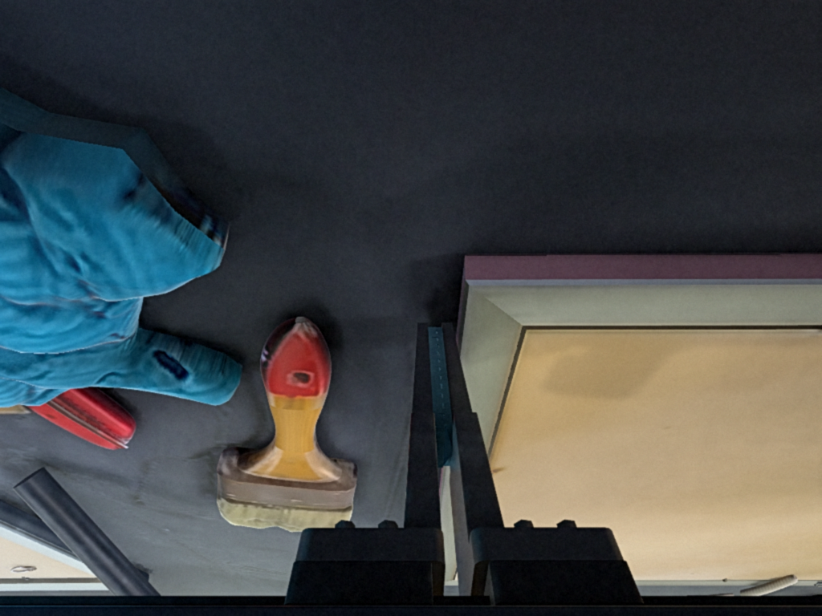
[INFO] Wrist camera up/down from the tool axis toward the paint brush seen at (291, 481): down
[INFO] finger alignment to the black tripod stand seen at (103, 563): 187 mm to the left, 169 mm down
[INFO] lateral correction for the paint brush seen at (291, 481): left
[INFO] fingertip-to-point (807, 565) lateral offset: 311 mm to the right
[INFO] jaw alignment to point (663, 506): 139 mm to the right, 141 mm down
[INFO] jaw tips to the paint brush seen at (291, 481) forward along the tool axis: 26 mm
